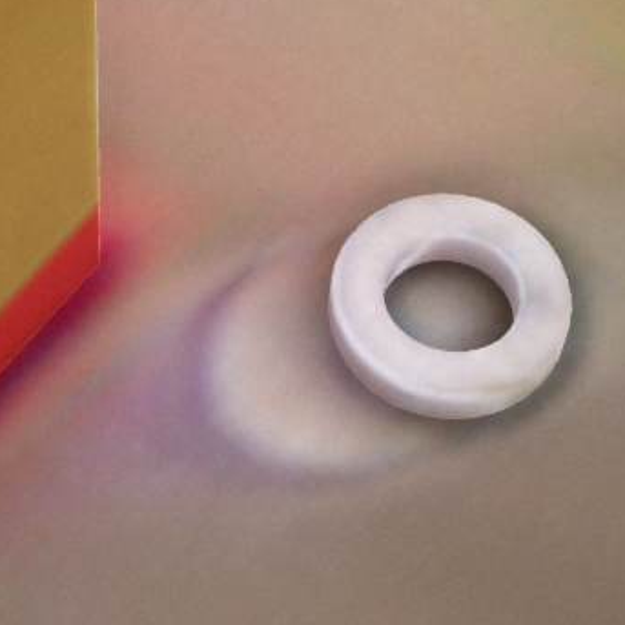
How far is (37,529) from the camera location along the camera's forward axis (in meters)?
0.324

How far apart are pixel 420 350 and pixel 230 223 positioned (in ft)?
0.131

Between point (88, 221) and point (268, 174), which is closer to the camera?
point (88, 221)

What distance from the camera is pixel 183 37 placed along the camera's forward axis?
37.2 cm

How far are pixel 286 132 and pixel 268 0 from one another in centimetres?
2.7

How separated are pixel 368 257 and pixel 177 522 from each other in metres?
0.049

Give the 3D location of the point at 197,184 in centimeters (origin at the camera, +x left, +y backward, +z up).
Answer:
(1.8, -35.7, 2.0)

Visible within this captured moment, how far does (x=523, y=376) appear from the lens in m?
0.332

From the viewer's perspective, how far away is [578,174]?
1.192ft

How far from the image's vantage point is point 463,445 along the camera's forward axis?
1.101ft

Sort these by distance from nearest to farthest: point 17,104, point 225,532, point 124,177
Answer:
point 17,104, point 225,532, point 124,177

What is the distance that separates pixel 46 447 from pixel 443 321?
6.3cm

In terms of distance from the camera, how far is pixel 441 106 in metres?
0.369

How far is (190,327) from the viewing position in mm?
343

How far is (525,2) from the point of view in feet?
1.251

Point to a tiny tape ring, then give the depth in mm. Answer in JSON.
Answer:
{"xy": [502, 235], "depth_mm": 345}

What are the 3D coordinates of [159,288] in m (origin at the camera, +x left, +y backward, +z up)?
(0.023, -0.346, 0.004)
